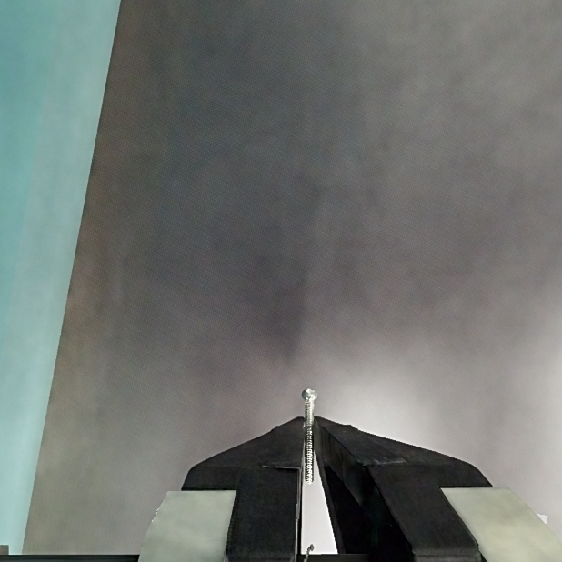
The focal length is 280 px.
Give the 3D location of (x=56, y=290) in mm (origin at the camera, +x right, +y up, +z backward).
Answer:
(-104, -4, -133)

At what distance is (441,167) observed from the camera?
0.156m

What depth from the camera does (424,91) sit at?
0.153 metres

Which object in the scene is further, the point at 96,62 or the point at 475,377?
the point at 475,377

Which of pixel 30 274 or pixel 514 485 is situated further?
pixel 514 485

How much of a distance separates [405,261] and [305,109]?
0.100 m

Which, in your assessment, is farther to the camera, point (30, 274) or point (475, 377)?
point (475, 377)

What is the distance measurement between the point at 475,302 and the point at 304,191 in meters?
0.115

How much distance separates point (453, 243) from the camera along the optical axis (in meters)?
0.158

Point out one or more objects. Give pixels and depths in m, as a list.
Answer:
- silver screw [309,451]: 0.126 m

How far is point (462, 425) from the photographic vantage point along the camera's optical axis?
165 mm

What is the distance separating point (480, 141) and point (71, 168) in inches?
8.14

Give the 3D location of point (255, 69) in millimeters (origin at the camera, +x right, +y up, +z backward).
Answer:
(-14, 114, -153)

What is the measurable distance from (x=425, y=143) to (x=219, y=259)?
130 mm

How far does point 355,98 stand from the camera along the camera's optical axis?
15.3cm

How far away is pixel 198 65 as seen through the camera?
15.3 centimetres

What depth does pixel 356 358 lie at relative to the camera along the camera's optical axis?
0.533 feet

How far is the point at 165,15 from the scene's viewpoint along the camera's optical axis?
15.1 cm
